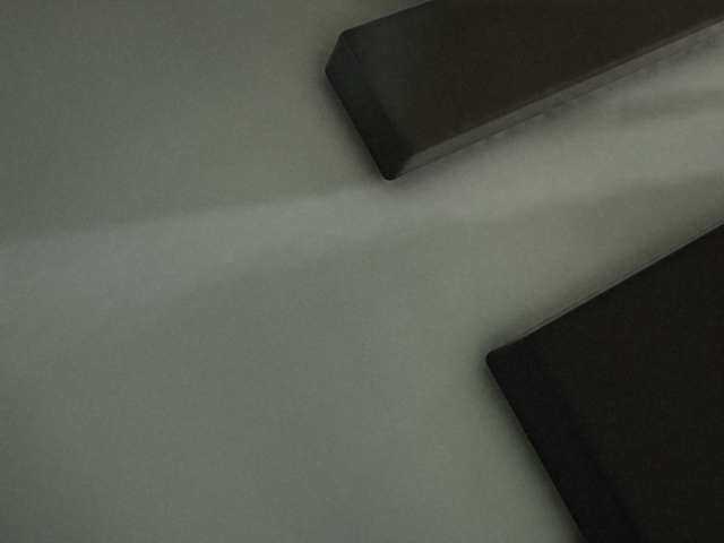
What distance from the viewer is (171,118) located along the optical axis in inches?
13.22

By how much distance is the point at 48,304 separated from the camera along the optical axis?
30.2 cm

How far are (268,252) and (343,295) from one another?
35 millimetres

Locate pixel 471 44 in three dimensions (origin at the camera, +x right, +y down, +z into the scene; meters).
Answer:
(0.047, -0.097, 0.345)

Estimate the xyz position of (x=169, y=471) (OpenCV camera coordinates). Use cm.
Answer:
(-7.1, 7.3, 29.7)

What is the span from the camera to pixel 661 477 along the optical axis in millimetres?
300

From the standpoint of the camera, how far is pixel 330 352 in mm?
326

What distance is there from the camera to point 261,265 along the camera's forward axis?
329mm

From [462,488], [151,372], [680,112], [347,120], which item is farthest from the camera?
[680,112]

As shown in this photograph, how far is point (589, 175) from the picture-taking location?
38.5 centimetres

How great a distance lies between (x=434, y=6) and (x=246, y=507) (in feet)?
0.718

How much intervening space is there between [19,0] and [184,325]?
151 millimetres

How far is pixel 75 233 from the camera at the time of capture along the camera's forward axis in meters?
0.312

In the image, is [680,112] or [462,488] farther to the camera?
[680,112]

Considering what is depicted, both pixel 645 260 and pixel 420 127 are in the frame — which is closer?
pixel 420 127

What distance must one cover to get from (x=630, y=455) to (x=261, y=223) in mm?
169

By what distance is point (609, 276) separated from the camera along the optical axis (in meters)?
0.372

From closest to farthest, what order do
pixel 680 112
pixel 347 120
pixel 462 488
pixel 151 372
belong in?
pixel 151 372
pixel 462 488
pixel 347 120
pixel 680 112

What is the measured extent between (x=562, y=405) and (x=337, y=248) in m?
0.111

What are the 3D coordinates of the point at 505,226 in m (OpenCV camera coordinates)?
(0.064, -0.020, 0.365)

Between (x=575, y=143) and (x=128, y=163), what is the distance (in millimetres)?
207

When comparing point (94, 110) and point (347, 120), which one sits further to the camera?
point (347, 120)

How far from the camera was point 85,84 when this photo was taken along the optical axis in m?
0.330
